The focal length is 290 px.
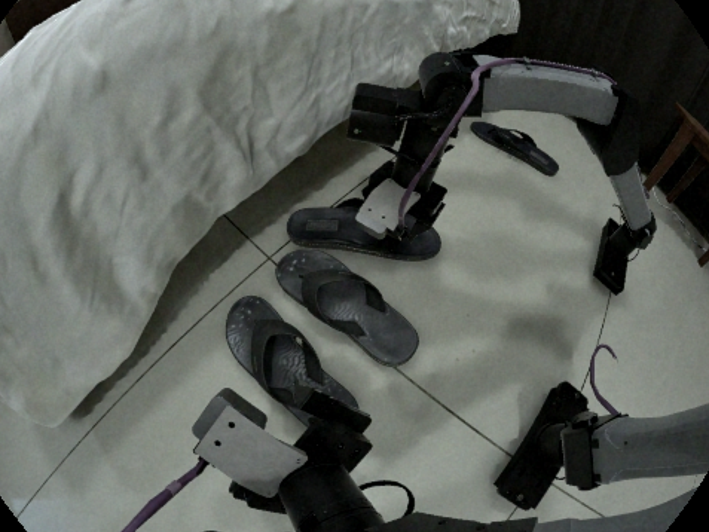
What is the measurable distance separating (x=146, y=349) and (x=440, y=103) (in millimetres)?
580

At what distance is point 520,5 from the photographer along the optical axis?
66.5 cm

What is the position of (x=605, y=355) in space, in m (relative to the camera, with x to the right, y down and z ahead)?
(0.498, 0.180, 0.400)

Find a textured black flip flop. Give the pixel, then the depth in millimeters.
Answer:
(317, 274), 437 millimeters

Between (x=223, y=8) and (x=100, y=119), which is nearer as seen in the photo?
(x=100, y=119)

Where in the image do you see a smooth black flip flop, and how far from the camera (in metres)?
[537,158], 0.654 metres

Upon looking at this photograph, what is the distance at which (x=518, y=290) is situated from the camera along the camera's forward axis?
47.6 cm

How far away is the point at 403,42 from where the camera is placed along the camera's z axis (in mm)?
404

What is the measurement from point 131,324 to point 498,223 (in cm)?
68.9

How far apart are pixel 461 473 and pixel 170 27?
2.168 ft

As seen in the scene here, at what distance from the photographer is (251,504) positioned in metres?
0.16

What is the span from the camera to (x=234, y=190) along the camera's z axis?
1.195ft

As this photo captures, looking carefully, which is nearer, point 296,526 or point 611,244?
point 296,526

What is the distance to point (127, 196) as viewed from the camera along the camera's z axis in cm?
23.7

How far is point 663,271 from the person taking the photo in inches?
19.43

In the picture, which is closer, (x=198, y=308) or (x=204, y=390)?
(x=204, y=390)

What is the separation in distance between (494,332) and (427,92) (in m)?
0.38

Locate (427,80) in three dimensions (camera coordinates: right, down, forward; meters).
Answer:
(0.075, -0.185, 0.243)

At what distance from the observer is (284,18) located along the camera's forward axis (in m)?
0.26
